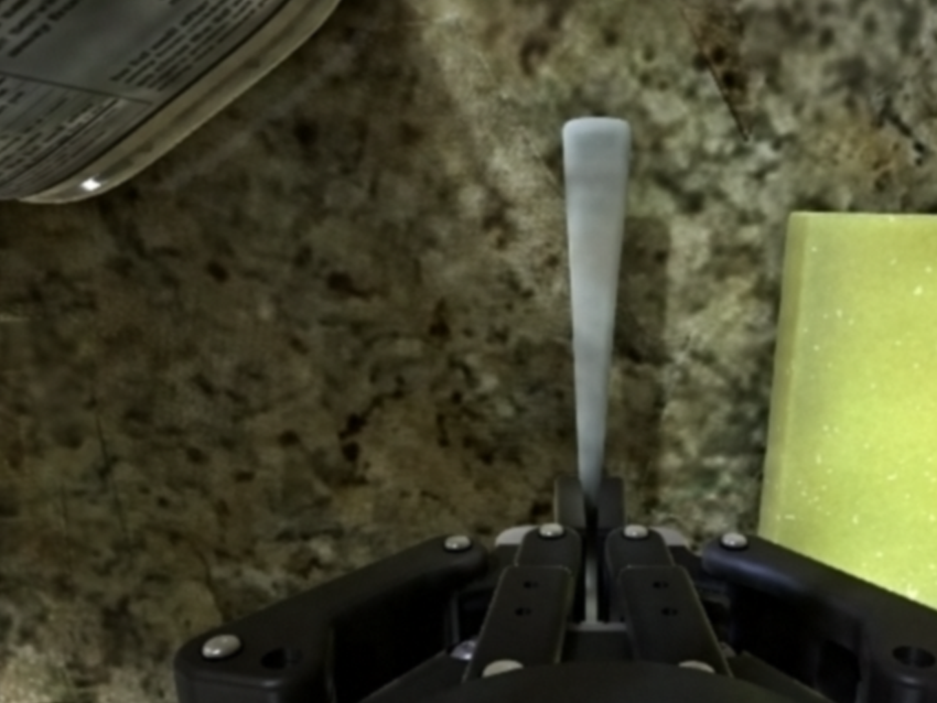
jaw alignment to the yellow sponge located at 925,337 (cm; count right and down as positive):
(+8.6, -4.3)
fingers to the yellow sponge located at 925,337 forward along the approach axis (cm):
1.3
